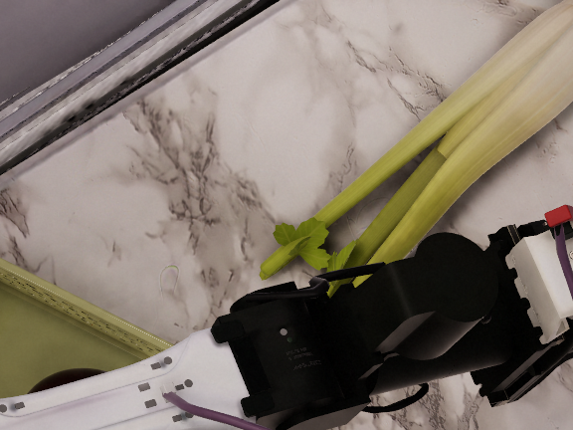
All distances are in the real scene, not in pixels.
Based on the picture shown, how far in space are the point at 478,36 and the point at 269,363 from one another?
39.5cm

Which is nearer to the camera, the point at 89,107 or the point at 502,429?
the point at 502,429

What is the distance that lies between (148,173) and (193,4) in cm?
13.0

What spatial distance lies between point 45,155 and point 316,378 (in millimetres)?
422

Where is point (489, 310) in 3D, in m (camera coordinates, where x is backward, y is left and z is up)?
(-1.738, -0.119, -0.055)

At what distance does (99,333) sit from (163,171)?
0.401 feet

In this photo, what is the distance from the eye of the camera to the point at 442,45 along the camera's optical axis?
2.056 meters

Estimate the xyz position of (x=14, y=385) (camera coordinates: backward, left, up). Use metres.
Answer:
(-2.066, 0.189, -0.118)

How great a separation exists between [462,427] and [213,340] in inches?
11.74

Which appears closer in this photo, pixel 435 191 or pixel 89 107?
pixel 435 191

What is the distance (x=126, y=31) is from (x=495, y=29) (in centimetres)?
28.5

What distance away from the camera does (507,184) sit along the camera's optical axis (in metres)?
2.021

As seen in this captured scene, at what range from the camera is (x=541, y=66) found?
1.990 meters

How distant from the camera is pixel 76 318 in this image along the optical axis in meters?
2.055

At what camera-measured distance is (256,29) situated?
6.859ft

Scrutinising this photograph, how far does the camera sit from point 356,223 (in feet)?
6.690

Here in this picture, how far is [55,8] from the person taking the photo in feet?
6.846

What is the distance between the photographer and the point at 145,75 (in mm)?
2140

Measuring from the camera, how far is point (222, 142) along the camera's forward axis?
207.6 centimetres

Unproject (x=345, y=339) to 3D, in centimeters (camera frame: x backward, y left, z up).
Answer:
(-177.2, -3.5, -7.4)
